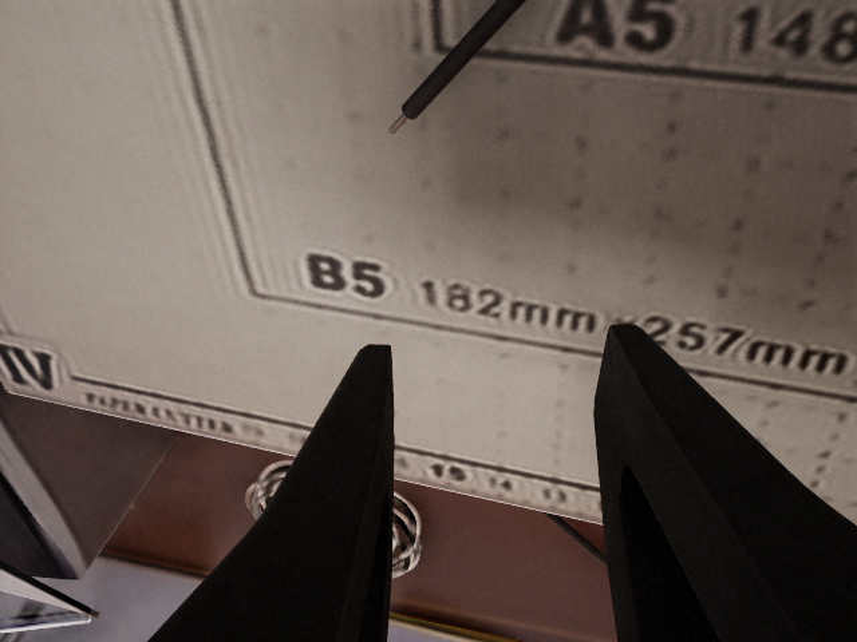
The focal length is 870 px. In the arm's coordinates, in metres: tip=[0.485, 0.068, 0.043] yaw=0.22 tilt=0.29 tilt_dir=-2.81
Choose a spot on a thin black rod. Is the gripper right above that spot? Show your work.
Thin black rod: pixel (492, 14)
Where the gripper would land: (542, 229)
Gap right in the image: about -0.009 m
Gap up in the image: about 0.030 m
Image right, in the arm's axes = (cos(yaw), sin(yaw)) = (cos(0.22), sin(0.22)) = (0.976, 0.218)
Image up, in the arm's axes = (-sin(yaw), cos(yaw)) = (-0.218, 0.976)
Move = gap right * image right + gap up * image up = -0.009 * (0.976, 0.218) + 0.030 * (-0.218, 0.976) = (-0.015, 0.027) m
New position = tip + move = (0.485, 0.068) + (-0.015, 0.027) = (0.470, 0.095) m
Length of the move = sqrt((-0.015)^2 + 0.027^2) = 0.031 m
Lined up (within 0.02 m)? 0.031 >= 0.02, so no
